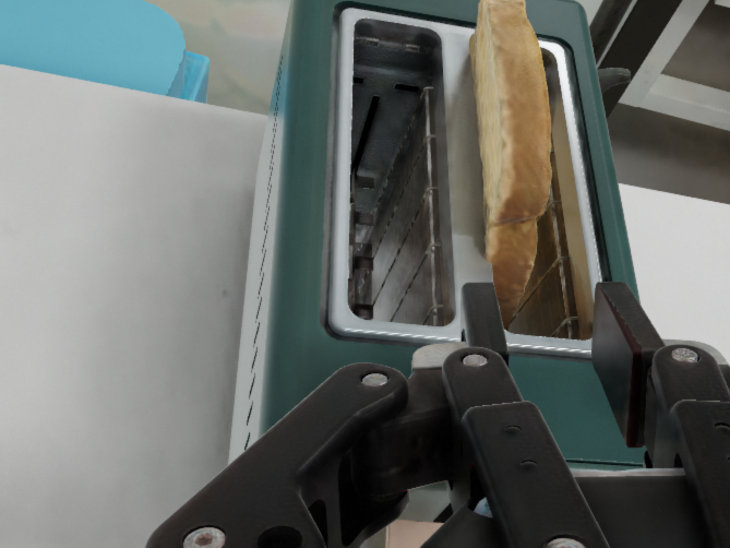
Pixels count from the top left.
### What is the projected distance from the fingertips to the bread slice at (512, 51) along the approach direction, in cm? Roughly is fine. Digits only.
9

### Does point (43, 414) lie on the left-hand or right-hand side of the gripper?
left

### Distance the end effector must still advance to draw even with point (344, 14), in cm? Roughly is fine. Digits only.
16

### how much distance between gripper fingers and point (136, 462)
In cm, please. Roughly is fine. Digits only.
25

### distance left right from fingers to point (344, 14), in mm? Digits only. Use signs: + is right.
-57

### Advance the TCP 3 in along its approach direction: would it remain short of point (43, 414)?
yes

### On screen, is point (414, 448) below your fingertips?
yes

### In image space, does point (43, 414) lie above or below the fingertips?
below

